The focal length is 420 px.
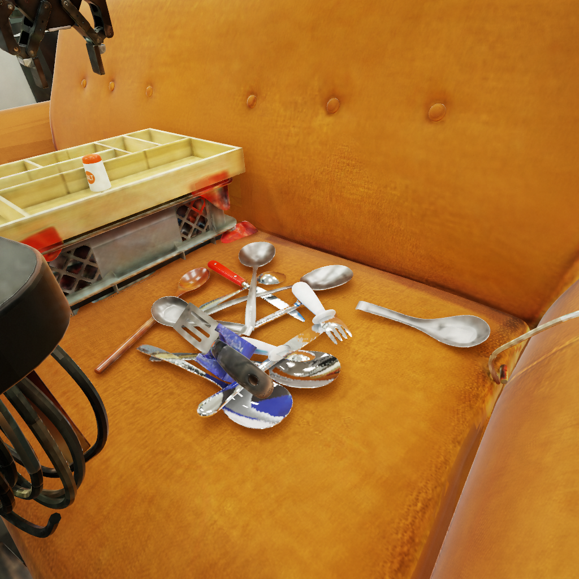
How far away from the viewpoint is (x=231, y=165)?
0.728m

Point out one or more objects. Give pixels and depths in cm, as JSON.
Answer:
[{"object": "metal spoon", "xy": [461, 334], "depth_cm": 49.6}, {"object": "wooden spoon", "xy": [191, 282], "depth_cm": 65.1}, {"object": "white bottle", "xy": [94, 167], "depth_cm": 66.8}, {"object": "white handled fork", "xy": [322, 315], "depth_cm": 52.3}]

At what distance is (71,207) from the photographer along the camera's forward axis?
0.553 meters

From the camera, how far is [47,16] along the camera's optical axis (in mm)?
515

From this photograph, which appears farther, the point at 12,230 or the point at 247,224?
the point at 247,224

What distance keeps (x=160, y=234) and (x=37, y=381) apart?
46.0 cm

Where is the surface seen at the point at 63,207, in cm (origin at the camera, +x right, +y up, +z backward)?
(-29.6, 10.8, -54.5)

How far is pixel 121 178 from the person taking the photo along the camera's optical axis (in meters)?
0.737

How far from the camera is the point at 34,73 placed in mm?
549

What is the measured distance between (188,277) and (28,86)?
1.259 m

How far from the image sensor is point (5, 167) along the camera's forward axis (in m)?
0.731

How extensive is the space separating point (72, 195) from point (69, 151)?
174 mm

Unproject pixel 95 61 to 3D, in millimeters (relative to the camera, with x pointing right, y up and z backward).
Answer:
(-277, 325, -595)

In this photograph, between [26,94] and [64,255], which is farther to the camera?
[26,94]

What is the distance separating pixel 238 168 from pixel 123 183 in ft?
0.652

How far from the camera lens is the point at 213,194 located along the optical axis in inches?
28.45

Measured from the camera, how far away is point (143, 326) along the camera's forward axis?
0.556m
